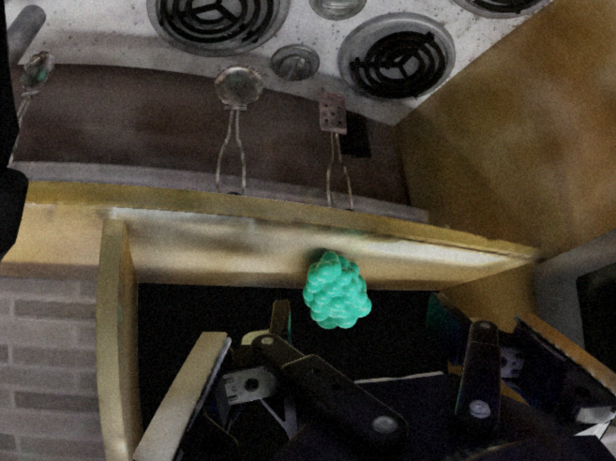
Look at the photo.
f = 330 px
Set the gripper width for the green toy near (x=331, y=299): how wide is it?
39 mm.
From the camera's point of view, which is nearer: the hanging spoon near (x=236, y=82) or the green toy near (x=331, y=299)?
The green toy.
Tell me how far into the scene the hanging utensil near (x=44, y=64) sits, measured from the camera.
170 mm.
